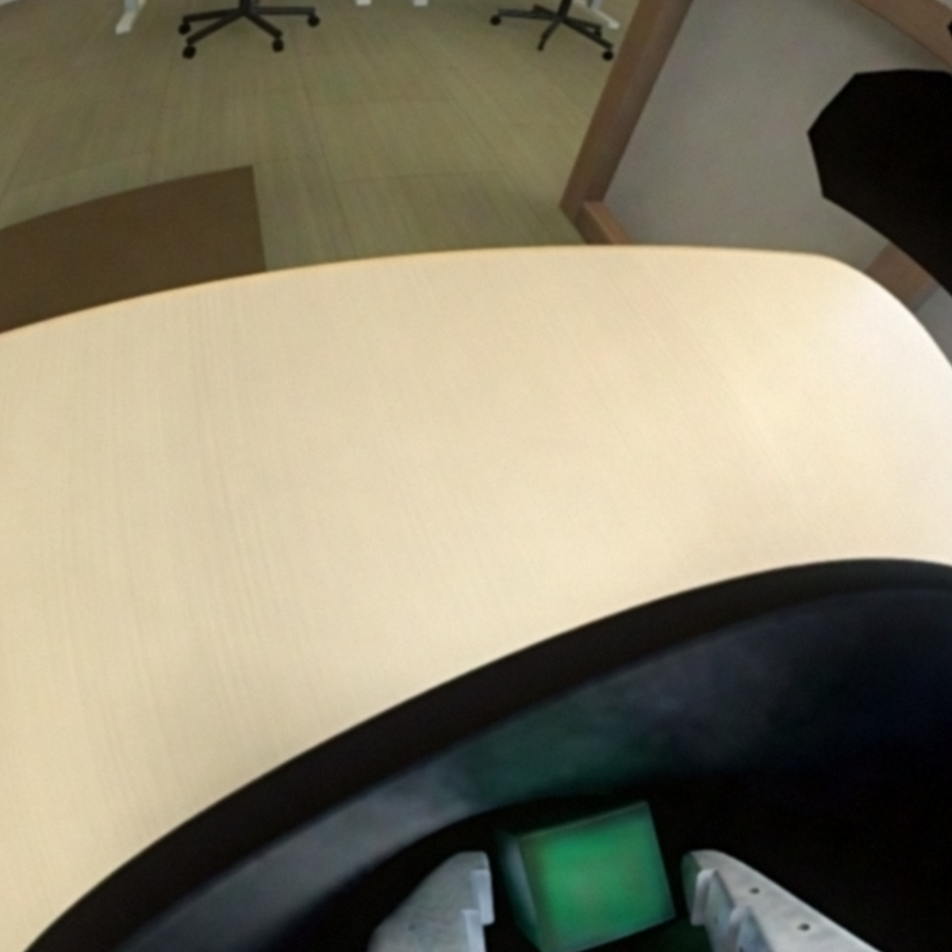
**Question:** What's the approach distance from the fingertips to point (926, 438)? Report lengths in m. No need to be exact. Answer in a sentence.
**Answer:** Depth-wise, along the approach, point (926, 438) lies in front of the fingers by 0.11 m.

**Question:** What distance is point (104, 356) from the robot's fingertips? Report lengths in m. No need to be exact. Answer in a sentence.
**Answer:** The distance from the fingertips to point (104, 356) is 0.15 m.

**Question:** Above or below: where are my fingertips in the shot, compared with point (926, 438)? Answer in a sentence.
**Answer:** The fingertips appear below point (926, 438) in the shot.

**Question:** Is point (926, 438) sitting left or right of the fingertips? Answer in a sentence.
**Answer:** To grasp point (926, 438), the jaws have to slide right.

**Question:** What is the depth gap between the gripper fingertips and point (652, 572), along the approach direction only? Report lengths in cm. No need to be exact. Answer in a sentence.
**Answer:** The forward distance from the fingertips along the gripper's axis to point (652, 572) is 5 cm.

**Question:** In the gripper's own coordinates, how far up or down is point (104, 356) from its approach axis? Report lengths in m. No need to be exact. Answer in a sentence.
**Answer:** The gripper's vertical error to point (104, 356), expressed in its own frame, is 0.09 m up.

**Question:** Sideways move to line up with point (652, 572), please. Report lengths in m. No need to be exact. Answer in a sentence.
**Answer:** Lining my fingers up with point (652, 572) takes a sideways move of 0.02 m right.

